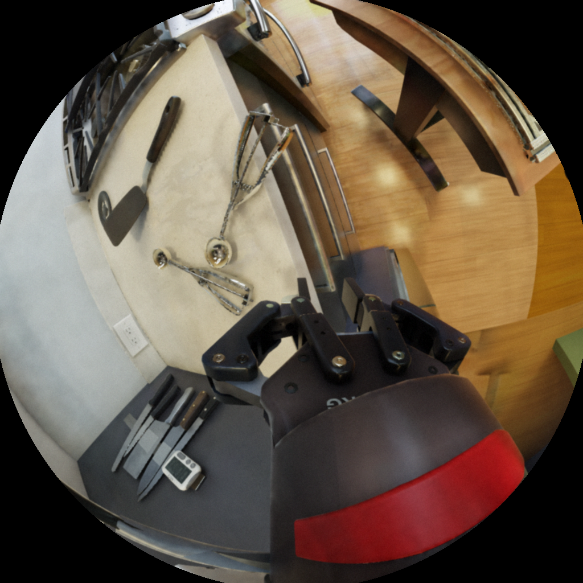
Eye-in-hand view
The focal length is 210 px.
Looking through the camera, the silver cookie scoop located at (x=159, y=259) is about 325 millimeters away.
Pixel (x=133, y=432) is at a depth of 337 millimeters.
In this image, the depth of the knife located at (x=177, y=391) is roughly 467 millimeters.
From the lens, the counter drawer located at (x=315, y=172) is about 389 millimeters away.
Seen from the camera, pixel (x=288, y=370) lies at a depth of 76 millimeters.
